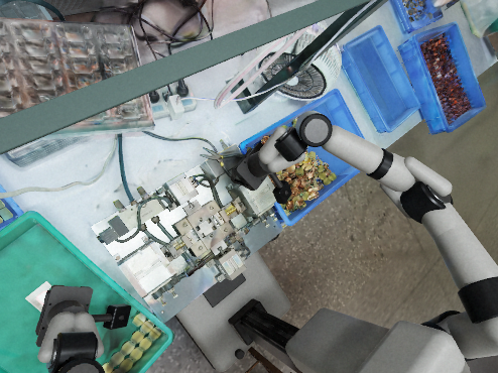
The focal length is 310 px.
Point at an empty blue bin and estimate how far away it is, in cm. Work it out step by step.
Pixel: (377, 85)
Edges: (356, 36), (400, 124)
Size in pixels = sqrt((400 - 356)^2 + (124 - 36)^2) = 98 px
True size: about 37.3 cm
Depth = focal length * true size / size in pixels = 310 * 37.3 / 98 = 118.0 cm
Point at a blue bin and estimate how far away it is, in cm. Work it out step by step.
Pixel: (422, 93)
Edges: (425, 31), (459, 126)
Size in pixels = sqrt((459 - 425)^2 + (126 - 31)^2) = 101 px
True size: about 43.0 cm
Depth = focal length * true size / size in pixels = 310 * 43.0 / 101 = 132.0 cm
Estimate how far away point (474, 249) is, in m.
0.575
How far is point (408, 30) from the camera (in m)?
1.388
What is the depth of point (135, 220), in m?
0.757
